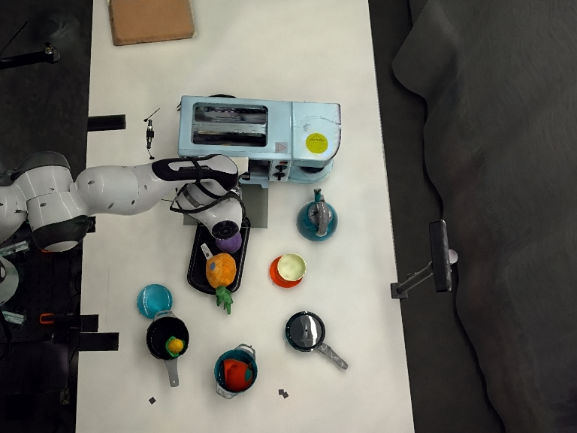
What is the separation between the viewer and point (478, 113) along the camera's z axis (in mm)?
2362

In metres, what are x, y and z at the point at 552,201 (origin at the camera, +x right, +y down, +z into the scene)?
(0.785, -0.046, 2.022)

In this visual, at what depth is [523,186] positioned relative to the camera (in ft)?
6.999

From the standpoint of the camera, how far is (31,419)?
8.232ft

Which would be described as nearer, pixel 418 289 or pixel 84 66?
pixel 418 289

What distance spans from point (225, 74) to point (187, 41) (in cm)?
16.9

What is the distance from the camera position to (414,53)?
282.9cm

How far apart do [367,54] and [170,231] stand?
874 millimetres

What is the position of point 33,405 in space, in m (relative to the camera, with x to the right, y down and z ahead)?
(-0.947, 0.702, 2.525)

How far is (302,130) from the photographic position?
190.5 cm

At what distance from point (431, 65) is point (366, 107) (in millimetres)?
753

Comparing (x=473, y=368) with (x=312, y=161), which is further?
(x=473, y=368)

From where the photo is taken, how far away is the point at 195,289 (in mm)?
1947

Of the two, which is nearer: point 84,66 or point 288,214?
point 288,214

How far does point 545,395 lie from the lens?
7.129 feet

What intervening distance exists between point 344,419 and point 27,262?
3.294 ft

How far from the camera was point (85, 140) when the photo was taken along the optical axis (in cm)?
287.8

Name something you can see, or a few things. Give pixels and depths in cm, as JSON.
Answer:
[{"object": "black pot", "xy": [170, 328], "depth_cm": 189.4}, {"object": "teal kettle", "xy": [329, 231], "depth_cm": 198.9}, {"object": "teal plate", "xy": [148, 297], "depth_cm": 192.4}, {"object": "red plush fruit", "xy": [241, 372], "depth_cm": 180.9}, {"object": "orange pineapple", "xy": [217, 268], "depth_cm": 188.5}]
